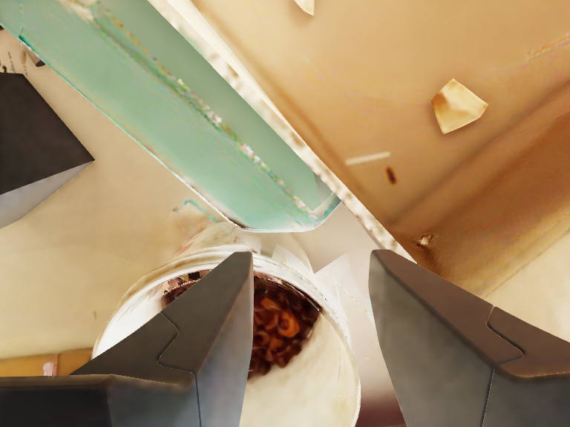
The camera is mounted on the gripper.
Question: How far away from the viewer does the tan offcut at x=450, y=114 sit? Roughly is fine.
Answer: About 8 in.

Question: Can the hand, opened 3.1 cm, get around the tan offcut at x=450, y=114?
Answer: Yes.

